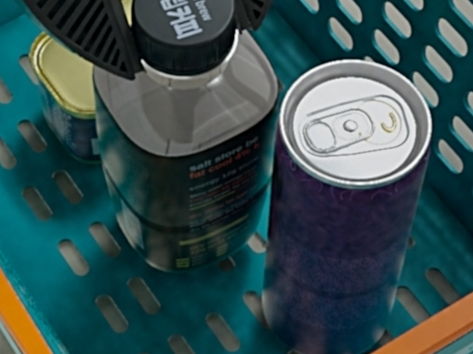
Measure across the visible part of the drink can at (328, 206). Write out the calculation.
Physical span ≈ 5.5 cm
Opposite edges: (270, 193), (412, 226)
Span in the image = √((412 - 270)² + (226 - 193)²) = 146 px
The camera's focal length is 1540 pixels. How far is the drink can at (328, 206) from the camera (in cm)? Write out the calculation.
Depth = focal length × physical span / span in the image = 1540 × 5.5 / 146 = 58.0 cm
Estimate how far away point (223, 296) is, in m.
0.694
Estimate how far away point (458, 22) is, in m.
0.654
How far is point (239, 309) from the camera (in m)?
0.690
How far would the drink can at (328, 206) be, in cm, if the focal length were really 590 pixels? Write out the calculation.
Depth = focal length × physical span / span in the image = 590 × 5.5 / 146 = 22.2 cm
